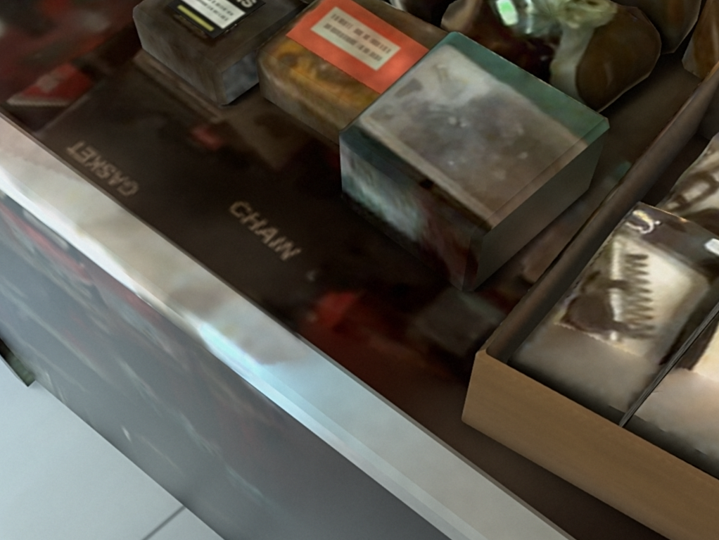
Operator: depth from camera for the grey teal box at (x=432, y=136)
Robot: It's 46.1 centimeters away.
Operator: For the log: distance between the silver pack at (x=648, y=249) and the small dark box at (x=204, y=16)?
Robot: Best guess: 27.2 centimeters.
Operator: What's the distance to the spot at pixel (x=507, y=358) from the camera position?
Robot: It's about 45.5 centimeters away.
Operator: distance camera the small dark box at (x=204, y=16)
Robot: The camera is 53.5 centimeters from the small dark box at (x=204, y=16).
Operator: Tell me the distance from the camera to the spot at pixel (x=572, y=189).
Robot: Somewhere near 49.4 centimeters.
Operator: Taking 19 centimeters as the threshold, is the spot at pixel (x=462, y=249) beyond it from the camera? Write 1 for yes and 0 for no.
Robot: 1
